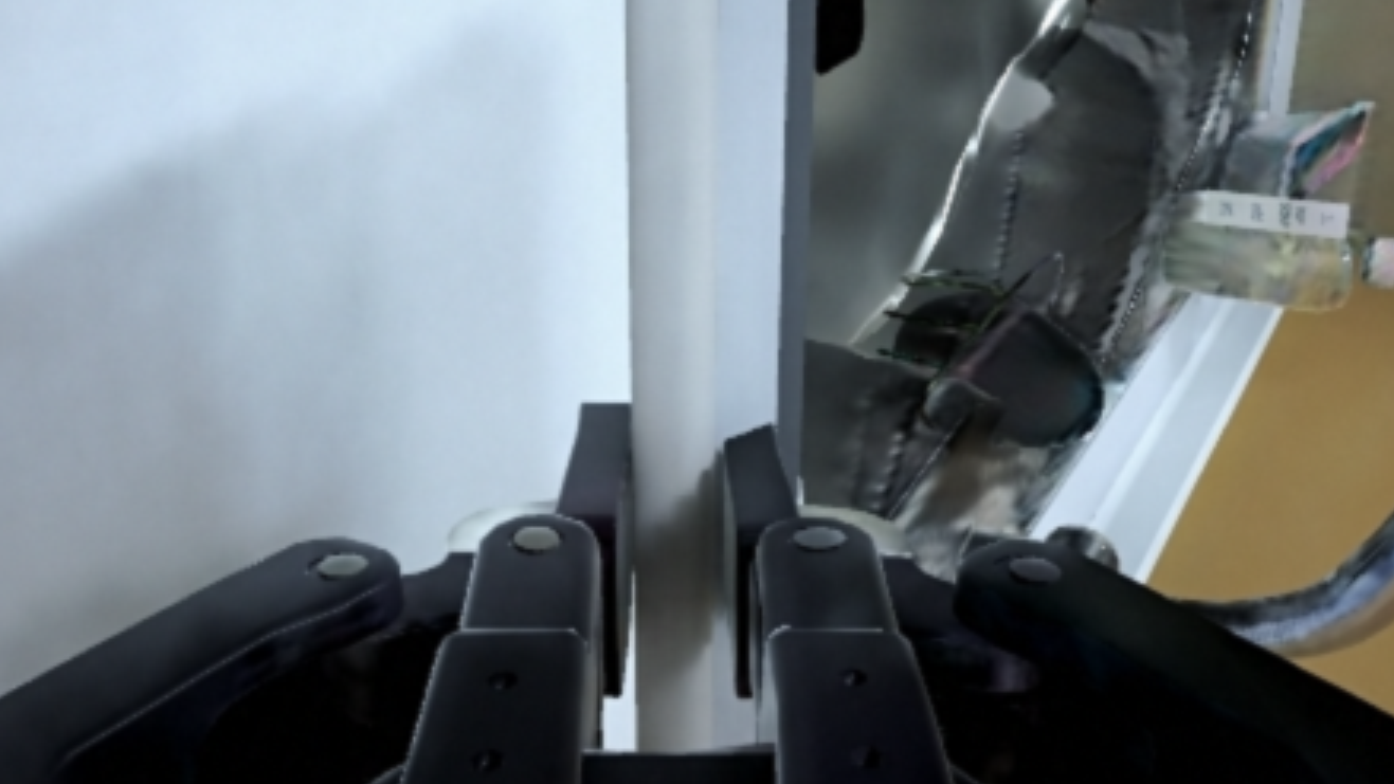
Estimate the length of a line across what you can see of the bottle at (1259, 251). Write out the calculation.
Real span ≈ 8.4 cm
Opposite edges: (1254, 301), (1265, 197)
Apparent span = √((1265 − 1254)² + (301 − 197)²) = 105 px
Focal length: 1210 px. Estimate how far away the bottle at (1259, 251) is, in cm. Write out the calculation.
Depth = focal length × real span / apparent span = 1210 × 8.4 / 105 = 96.8 cm
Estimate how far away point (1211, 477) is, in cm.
95.8
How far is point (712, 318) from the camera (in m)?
0.141
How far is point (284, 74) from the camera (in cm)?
24.6
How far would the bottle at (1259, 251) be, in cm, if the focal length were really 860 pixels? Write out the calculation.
Depth = focal length × real span / apparent span = 860 × 8.4 / 105 = 68.8 cm
